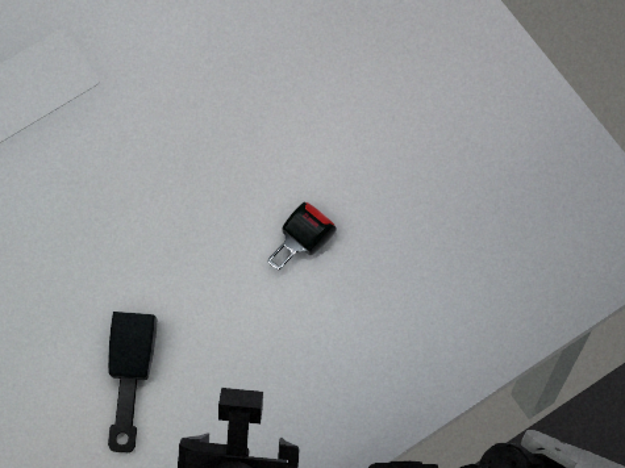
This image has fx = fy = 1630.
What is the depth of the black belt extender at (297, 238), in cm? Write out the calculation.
Actual span ≈ 8.5 cm
Opposite edges: (271, 265), (323, 213)
Span in the image = sqrt((323 - 271)^2 + (265 - 213)^2) = 74 px
Distance = focal length * actual span / span in the image = 1630 * 8.5 / 74 = 187.2 cm
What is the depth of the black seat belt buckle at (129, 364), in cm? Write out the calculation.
Actual span ≈ 15.6 cm
Opposite edges: (121, 452), (135, 313)
Span in the image = sqrt((135 - 121)^2 + (452 - 313)^2) = 140 px
Distance = focal length * actual span / span in the image = 1630 * 15.6 / 140 = 181.6 cm
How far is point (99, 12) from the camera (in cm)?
201.5
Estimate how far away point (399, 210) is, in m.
1.925
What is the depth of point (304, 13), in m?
2.016
